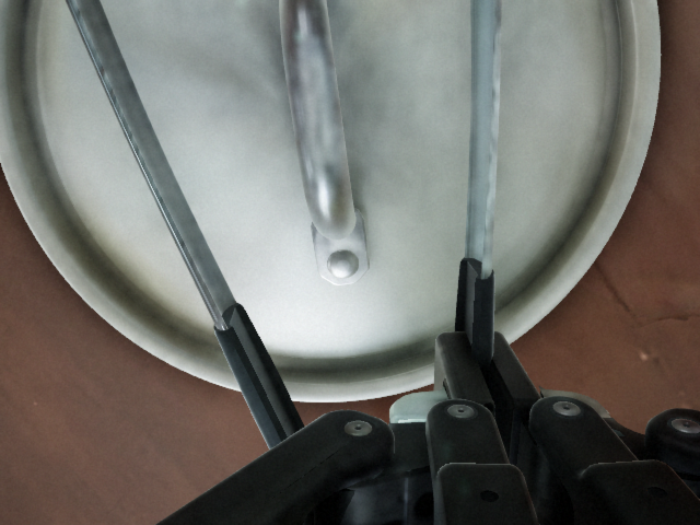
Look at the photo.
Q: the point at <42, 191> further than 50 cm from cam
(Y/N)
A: N
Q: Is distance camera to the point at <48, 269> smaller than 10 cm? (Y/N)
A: N
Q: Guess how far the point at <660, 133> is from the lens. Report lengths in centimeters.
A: 21.2 cm from the camera.
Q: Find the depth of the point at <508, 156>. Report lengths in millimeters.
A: Close to 204 mm.
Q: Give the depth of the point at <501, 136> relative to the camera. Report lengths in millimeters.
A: Looks like 201 mm.
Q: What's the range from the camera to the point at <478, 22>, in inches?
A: 5.6 in, roughly.
